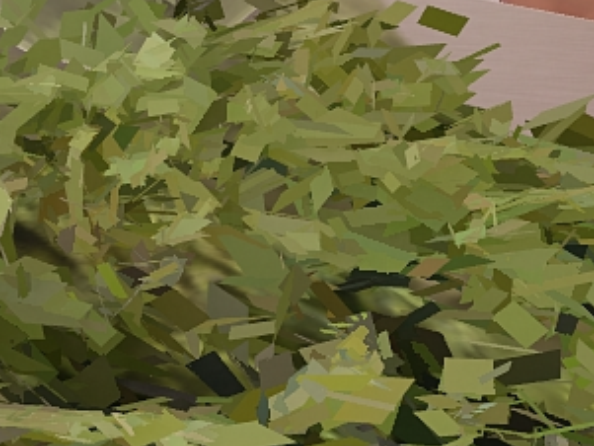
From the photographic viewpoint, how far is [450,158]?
19.2cm

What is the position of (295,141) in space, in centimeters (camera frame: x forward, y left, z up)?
(22.7, 0.1, 1.8)

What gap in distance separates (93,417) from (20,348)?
2.10 inches

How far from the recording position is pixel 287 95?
0.232 meters

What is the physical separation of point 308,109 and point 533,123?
1.97 inches

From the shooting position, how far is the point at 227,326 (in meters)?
0.185

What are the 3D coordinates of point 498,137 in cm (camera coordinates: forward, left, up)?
(19.9, -3.9, 1.7)

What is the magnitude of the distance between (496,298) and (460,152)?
0.029 meters

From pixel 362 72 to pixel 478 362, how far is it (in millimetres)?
112

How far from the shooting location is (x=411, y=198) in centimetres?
19.1

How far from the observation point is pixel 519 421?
0.530 feet

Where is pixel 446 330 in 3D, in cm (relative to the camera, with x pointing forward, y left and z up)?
(20.3, -3.0, -2.2)

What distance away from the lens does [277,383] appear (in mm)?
146

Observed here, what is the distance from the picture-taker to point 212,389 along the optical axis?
0.167 m

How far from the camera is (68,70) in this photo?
0.231 meters

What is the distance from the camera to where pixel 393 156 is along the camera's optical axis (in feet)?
0.619
